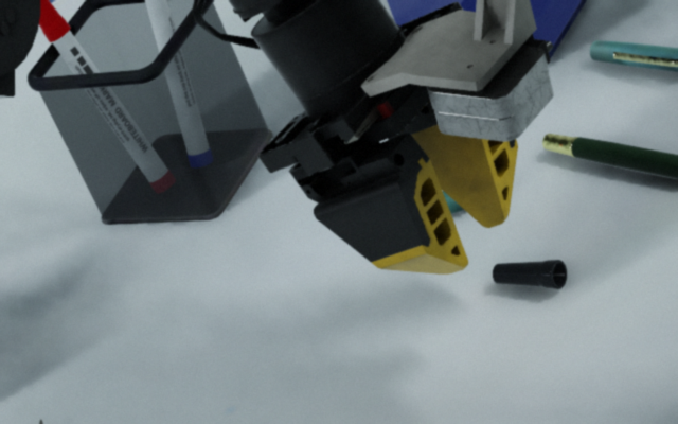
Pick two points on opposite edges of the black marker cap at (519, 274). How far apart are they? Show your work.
True span ≈ 3.6 cm
Edges: (492, 274), (566, 274)
Span in pixels = 566 − 492 = 74 px
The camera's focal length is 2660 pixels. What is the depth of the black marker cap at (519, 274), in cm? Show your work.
Distance from the camera = focal length × true span ÷ span in pixels = 2660 × 3.6 ÷ 74 = 129.4 cm
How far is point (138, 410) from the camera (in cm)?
129.1
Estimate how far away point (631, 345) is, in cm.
119.7
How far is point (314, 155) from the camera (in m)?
1.188
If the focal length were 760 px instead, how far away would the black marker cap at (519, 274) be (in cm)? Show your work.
Distance from the camera = focal length × true span ÷ span in pixels = 760 × 3.6 ÷ 74 = 37.0 cm
